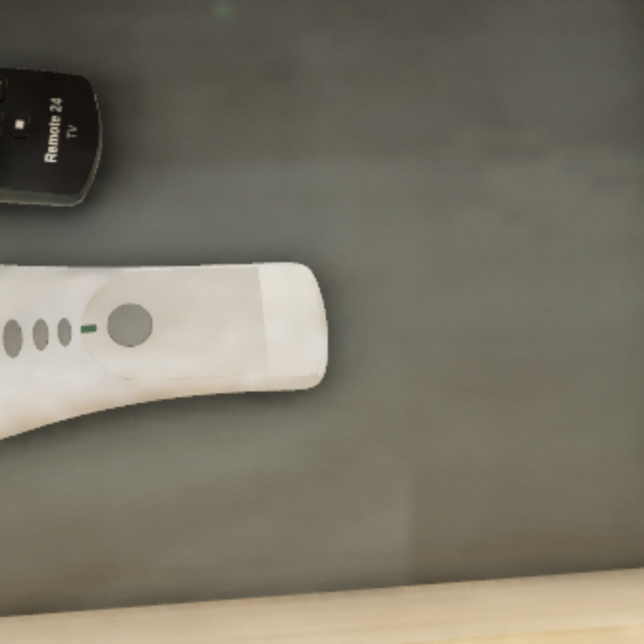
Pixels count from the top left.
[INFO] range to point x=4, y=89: 30.0 centimeters
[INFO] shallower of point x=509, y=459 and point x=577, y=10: point x=509, y=459
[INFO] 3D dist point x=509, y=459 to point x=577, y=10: 19.7 centimeters
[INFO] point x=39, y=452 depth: 28.4 centimeters
